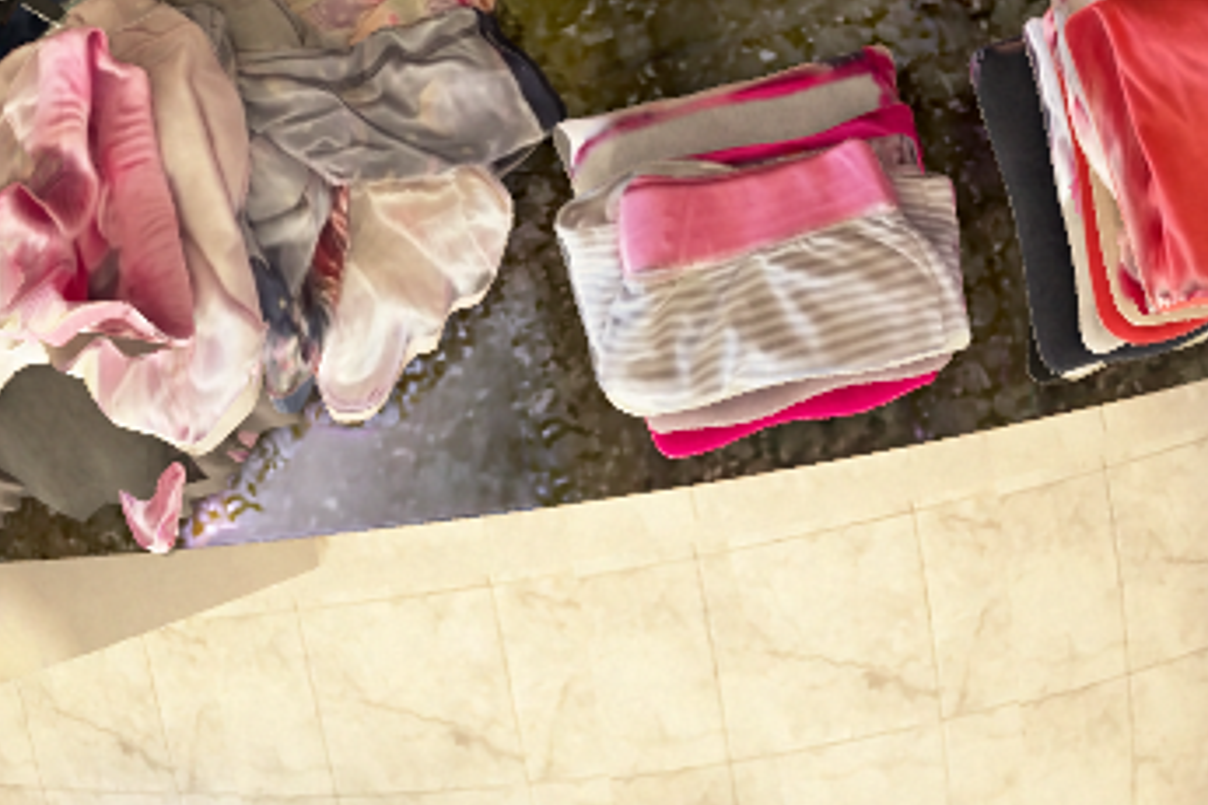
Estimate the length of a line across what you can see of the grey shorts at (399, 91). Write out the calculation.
True size ≈ 10.3 cm
Opposite edges: (385, 24), (416, 174)
Size in the image = √((416 - 385)² + (174 - 24)²) = 153 px
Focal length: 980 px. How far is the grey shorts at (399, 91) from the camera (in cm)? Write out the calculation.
Distance = focal length × true size / size in the image = 980 × 10.3 / 153 = 66.0 cm
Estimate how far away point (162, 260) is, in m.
0.553
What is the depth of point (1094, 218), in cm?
40.5
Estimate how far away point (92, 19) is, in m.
0.602
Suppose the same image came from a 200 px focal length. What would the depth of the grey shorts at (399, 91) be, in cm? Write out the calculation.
Distance = focal length × true size / size in the image = 200 × 10.3 / 153 = 13.5 cm
